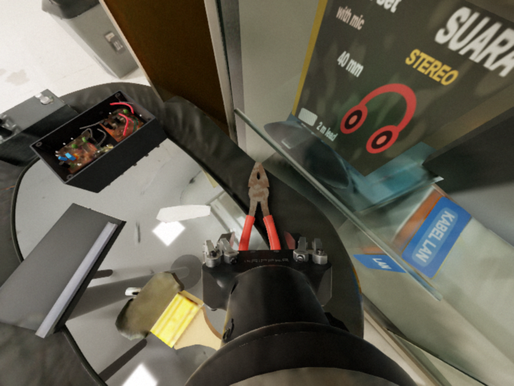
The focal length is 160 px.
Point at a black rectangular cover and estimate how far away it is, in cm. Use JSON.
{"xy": [49, 308], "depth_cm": 19.3}
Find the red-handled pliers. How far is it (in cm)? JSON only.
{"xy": [261, 195], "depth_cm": 24.5}
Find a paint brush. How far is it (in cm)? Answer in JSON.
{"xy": [163, 292], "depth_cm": 20.1}
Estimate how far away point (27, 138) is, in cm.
25.5
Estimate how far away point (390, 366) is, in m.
0.04
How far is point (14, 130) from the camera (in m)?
0.25
